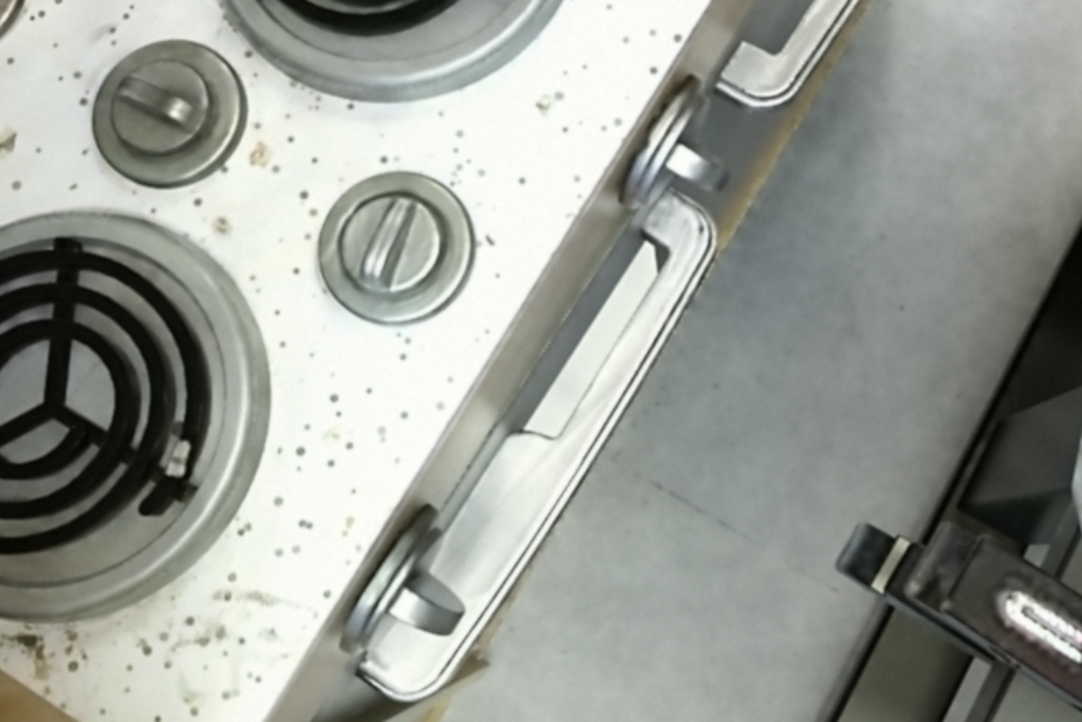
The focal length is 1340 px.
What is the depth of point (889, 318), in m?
1.025
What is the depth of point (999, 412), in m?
0.972
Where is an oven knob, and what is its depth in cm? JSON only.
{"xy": [679, 162], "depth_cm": 50.3}
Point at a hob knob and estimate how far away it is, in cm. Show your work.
Location: (380, 255)
Edge pixels: (355, 282), (428, 209)
Size in pixels = √((428 - 355)² + (282 - 209)²) = 103 px
Physical size ≈ 3.4 cm
Distance from the camera = focal length · physical size / size in pixels = 1340 · 3.4 / 103 = 44.2 cm
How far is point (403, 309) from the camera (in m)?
0.450
